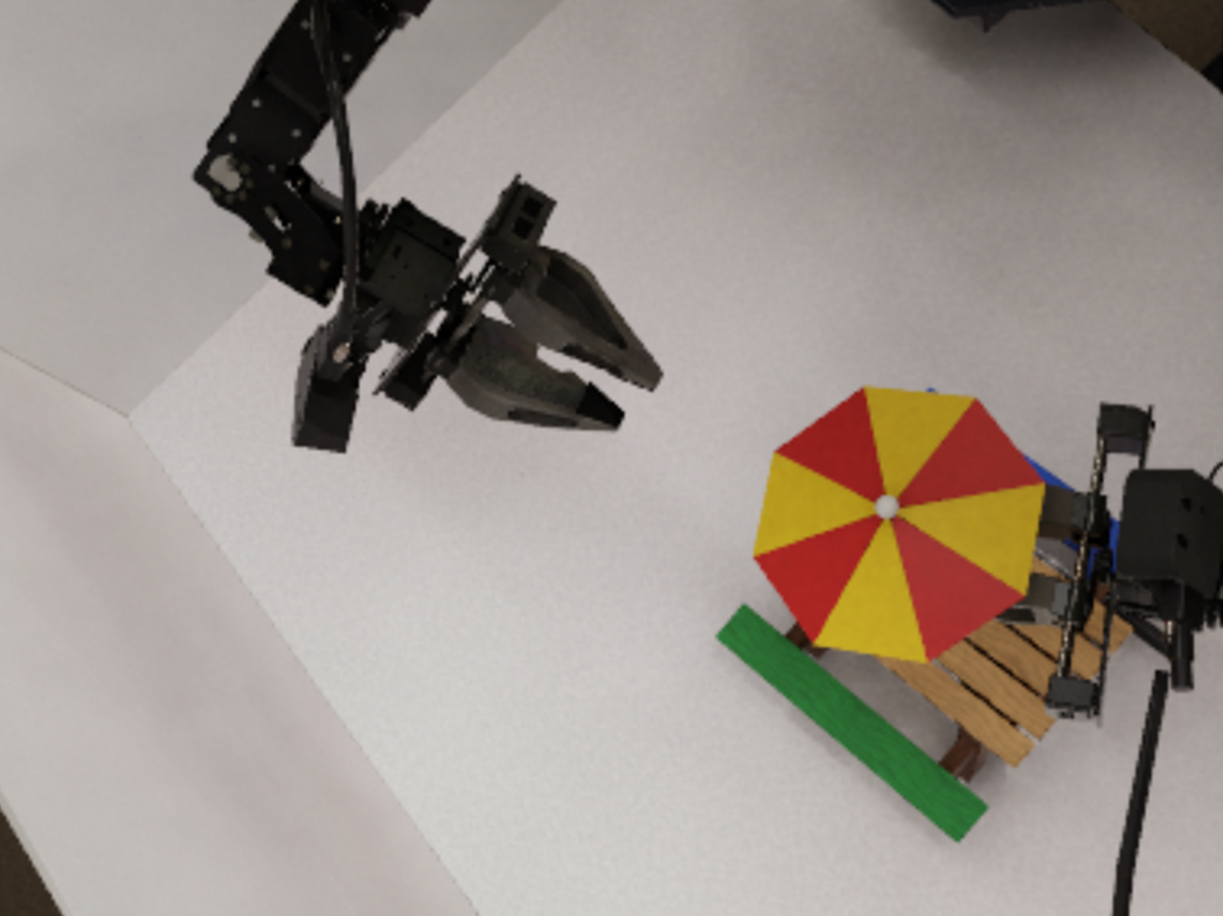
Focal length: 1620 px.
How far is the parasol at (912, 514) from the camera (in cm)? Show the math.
Actual span: about 12.9 cm
Opposite edges: (786, 604), (1012, 443)
Span in pixels = sqrt((1012 - 786)^2 + (604 - 443)^2) = 277 px
Depth = focal length * actual span / span in pixels = 1620 * 12.9 / 277 = 75.4 cm
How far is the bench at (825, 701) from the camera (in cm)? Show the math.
Actual span: about 18.9 cm
Opposite edges: (728, 620), (973, 825)
Span in pixels = sqrt((973 - 728)^2 + (825 - 620)^2) = 319 px
Depth = focal length * actual span / span in pixels = 1620 * 18.9 / 319 = 96.0 cm
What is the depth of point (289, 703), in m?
1.07
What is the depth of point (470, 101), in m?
1.22
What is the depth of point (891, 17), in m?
1.12
